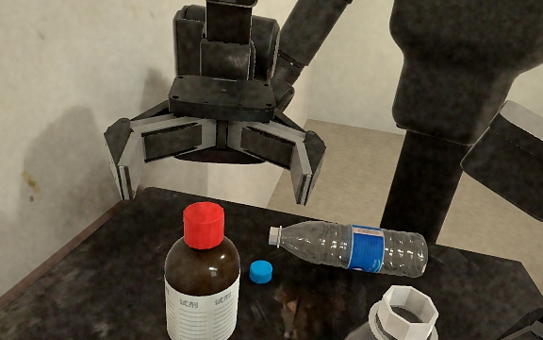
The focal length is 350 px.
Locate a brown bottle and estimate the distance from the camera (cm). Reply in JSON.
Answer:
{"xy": [198, 322], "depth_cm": 32.4}

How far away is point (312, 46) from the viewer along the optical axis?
667mm

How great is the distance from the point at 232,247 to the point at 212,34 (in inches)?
7.55

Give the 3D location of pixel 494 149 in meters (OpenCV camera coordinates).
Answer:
(0.094, -0.009, 0.144)

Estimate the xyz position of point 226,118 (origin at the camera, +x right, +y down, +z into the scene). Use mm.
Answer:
(-33, -38, 260)

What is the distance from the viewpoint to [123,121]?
245 mm

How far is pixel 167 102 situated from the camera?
28.3 cm

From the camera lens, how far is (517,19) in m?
0.489

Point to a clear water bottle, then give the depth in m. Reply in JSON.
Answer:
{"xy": [400, 254], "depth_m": 0.466}

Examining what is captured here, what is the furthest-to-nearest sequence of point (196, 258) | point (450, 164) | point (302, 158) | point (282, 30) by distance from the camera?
point (450, 164) → point (282, 30) → point (196, 258) → point (302, 158)

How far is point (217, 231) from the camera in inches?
12.14

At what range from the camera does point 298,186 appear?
0.776ft

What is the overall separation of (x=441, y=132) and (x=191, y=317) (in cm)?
53.2

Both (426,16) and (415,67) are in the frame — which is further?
(415,67)

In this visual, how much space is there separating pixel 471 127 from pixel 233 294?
0.503 metres

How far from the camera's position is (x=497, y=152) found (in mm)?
143

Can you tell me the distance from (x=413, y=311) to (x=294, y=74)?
59.0 centimetres

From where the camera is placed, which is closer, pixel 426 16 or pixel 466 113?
pixel 426 16

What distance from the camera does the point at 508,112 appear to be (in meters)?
0.146
